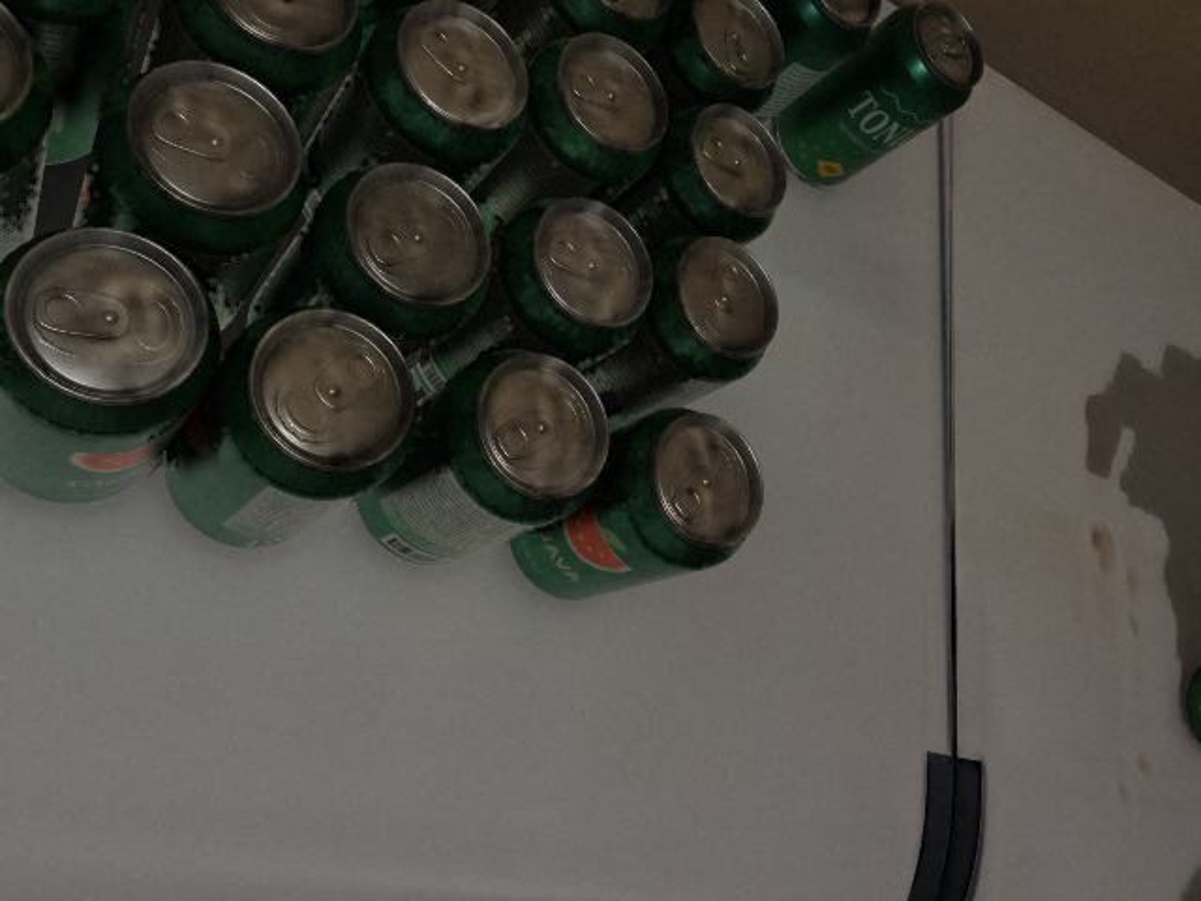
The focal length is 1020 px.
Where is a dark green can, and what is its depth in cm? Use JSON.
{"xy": [349, 419], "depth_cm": 32.9}
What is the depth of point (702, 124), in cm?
45.1
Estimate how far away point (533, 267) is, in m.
0.38
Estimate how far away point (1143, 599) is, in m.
0.74
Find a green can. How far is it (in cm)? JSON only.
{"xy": [66, 340], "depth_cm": 28.9}
